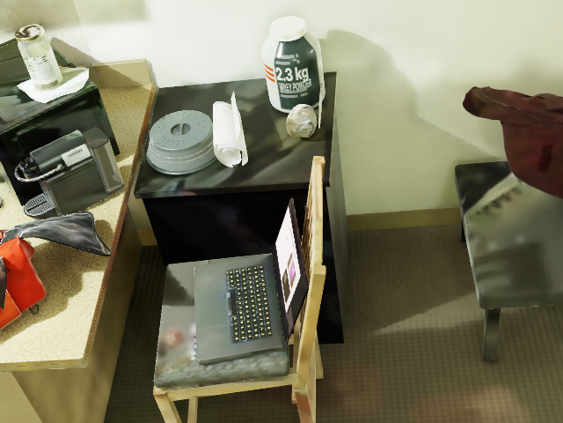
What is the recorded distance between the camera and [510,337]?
2942 millimetres

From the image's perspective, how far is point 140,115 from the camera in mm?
2789

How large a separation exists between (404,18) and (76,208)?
4.200ft

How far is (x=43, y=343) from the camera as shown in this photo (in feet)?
6.84

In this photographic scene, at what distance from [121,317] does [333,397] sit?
93.6 cm

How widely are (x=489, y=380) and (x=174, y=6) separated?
1.72 meters

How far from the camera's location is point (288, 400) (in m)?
2.87

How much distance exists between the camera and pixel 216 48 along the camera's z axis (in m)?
2.84

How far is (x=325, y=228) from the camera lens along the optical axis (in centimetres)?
260.2

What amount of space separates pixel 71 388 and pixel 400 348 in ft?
3.94

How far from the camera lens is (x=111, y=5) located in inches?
107.62

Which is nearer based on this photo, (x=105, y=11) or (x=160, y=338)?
(x=160, y=338)

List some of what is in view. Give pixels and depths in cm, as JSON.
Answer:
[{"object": "grey microwave cover", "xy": [164, 144], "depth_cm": 254.0}, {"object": "black coffee machine", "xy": [71, 180], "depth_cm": 236.4}, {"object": "laptop", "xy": [232, 316], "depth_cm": 229.0}, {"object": "paper towel roll", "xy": [222, 122], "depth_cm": 257.8}]

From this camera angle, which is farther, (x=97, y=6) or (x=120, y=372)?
(x=120, y=372)

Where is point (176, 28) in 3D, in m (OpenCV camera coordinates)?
(-0.372, -0.645, 2.788)

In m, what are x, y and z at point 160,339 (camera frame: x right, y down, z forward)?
(-0.352, 0.372, 2.293)

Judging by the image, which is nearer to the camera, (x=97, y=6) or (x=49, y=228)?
(x=49, y=228)

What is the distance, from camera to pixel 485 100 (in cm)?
252.5
